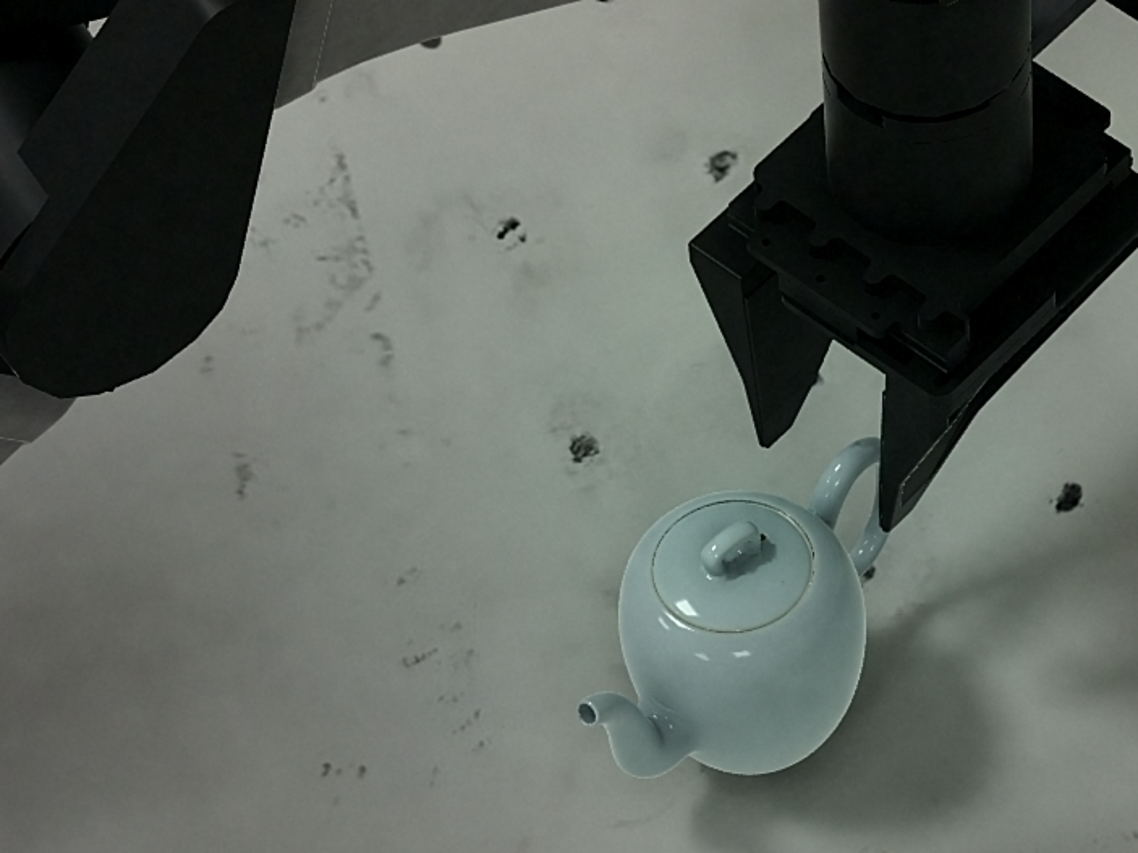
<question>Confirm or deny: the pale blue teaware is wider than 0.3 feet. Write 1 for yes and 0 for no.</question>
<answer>0</answer>
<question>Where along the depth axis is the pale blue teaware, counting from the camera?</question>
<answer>About 5.3 feet.</answer>
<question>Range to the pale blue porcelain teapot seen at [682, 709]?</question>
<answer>Estimated at 5.4 feet.</answer>
